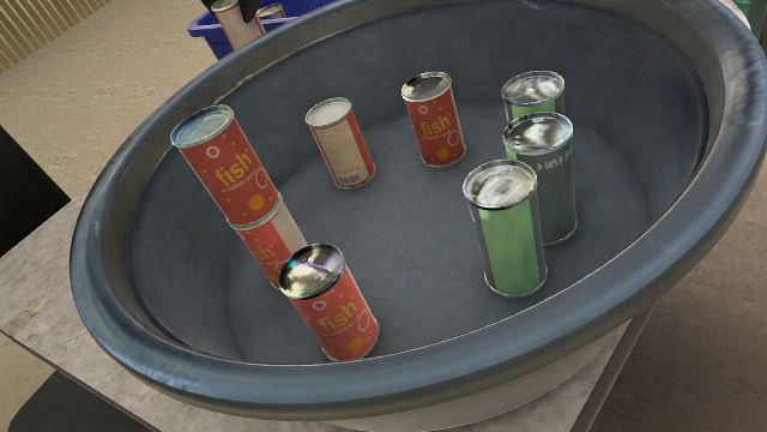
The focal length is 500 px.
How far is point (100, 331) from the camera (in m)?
0.292
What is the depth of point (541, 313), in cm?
21.7
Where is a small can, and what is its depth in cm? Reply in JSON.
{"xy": [513, 213], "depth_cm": 33.8}
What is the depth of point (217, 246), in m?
0.522
